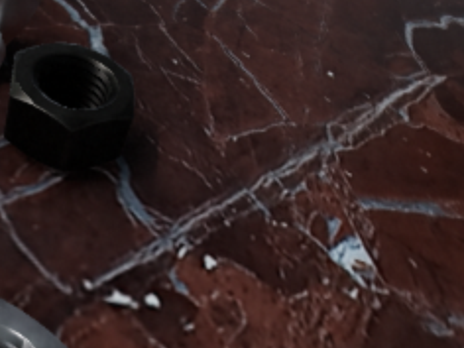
The true width of the black metal hardware at (x=77, y=75) is 2.3 centimetres.
